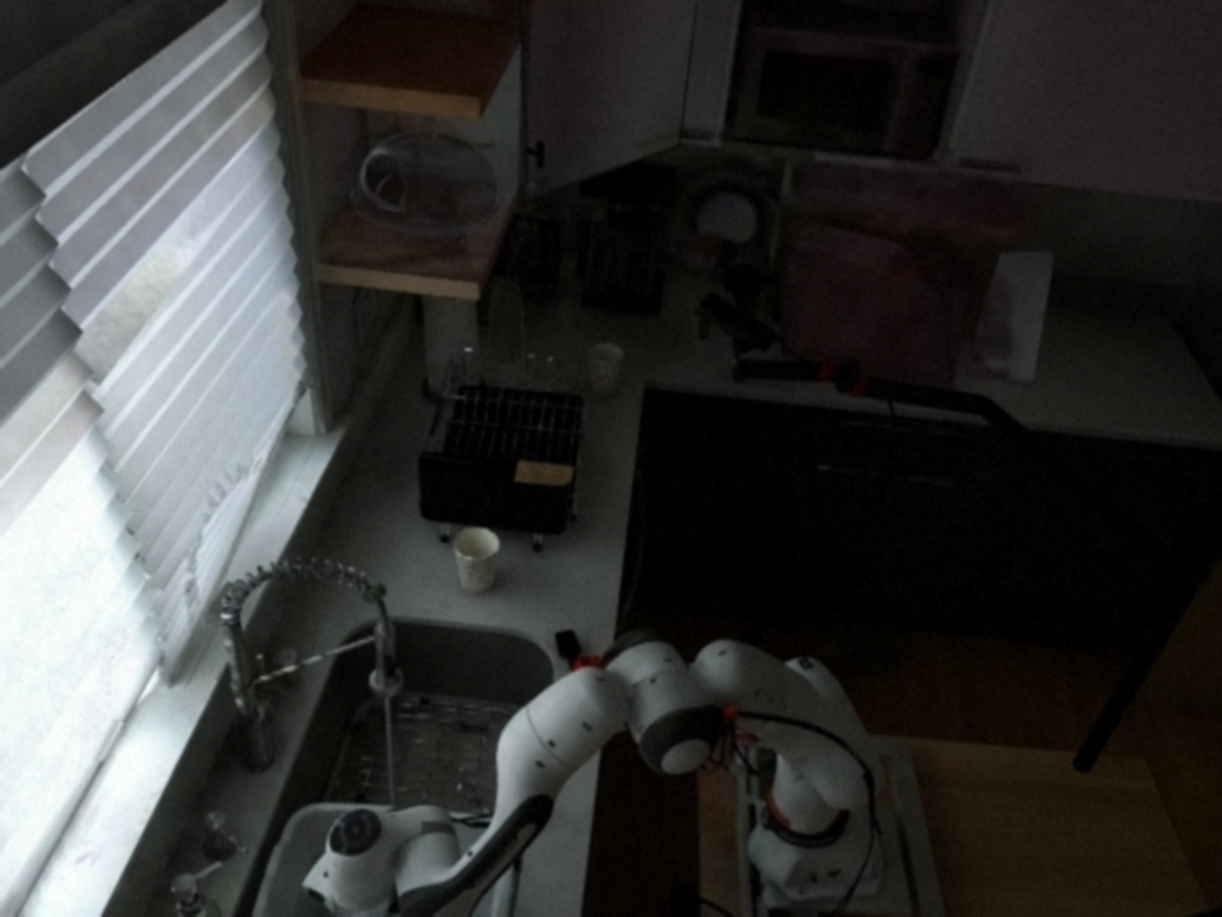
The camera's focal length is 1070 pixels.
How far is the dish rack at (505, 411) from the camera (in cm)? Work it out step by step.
Physical span ≈ 34.1 cm
Opposite edges: (426, 442), (580, 458)
Apparent span = √((580 - 426)² + (458 - 442)²) = 155 px
Distance from the camera = focal length × physical span / apparent span = 1070 × 34.1 / 155 = 235.4 cm
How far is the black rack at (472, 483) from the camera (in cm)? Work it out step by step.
Physical span ≈ 29.7 cm
Opposite edges: (418, 477), (569, 495)
Apparent span = √((569 - 418)² + (495 - 477)²) = 152 px
Distance from the camera = focal length × physical span / apparent span = 1070 × 29.7 / 152 = 209.1 cm
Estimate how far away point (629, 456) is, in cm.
246.3
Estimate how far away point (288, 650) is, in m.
1.852
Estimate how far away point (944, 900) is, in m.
1.843
